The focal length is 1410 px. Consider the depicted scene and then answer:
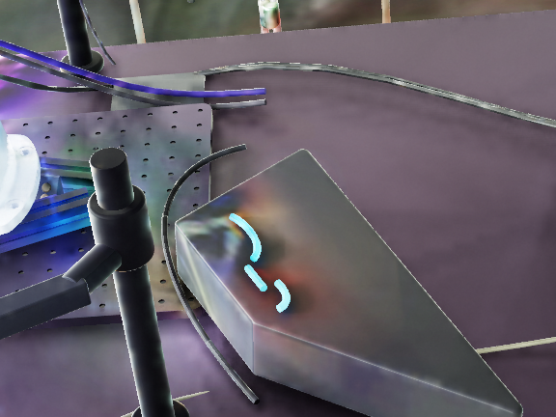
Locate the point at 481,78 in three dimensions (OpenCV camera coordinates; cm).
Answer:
(20.7, -13.2, 143.4)

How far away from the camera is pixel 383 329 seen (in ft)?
3.519

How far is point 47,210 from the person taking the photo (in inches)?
49.70

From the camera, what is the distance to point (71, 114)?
56.11 inches

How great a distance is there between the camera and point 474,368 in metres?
1.038

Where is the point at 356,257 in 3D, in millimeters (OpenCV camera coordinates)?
(64, 40, 1143)

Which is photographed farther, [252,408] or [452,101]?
[452,101]

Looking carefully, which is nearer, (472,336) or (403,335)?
(403,335)

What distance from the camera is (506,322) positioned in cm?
115.5

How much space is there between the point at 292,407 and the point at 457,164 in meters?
0.338

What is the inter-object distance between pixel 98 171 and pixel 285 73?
22.43 inches

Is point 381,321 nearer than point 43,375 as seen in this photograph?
Yes

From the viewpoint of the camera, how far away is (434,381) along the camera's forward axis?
102.7 cm

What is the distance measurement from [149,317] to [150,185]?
1.068 ft

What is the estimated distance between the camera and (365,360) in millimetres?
1047

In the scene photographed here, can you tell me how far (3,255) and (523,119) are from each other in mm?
505

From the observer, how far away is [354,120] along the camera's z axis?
1.395 metres
